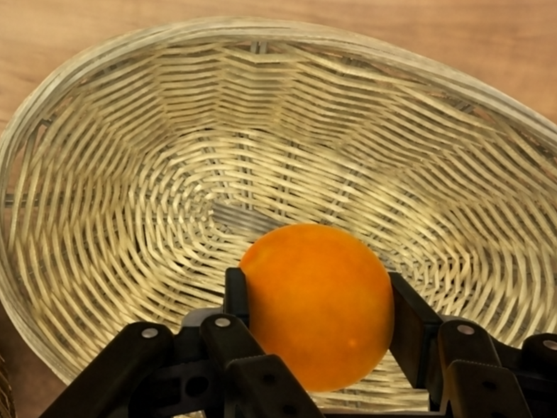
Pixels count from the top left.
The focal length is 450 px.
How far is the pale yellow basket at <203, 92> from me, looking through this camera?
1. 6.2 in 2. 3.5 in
1
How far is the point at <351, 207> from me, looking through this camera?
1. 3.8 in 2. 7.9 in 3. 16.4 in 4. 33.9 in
2
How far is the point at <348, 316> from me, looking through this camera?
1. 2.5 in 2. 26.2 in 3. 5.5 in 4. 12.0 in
3
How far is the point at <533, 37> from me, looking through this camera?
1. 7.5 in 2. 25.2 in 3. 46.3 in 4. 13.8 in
1
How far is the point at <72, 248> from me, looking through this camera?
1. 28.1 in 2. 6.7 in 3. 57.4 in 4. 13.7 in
2
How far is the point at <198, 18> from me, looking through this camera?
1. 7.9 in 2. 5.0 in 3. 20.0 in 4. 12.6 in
2
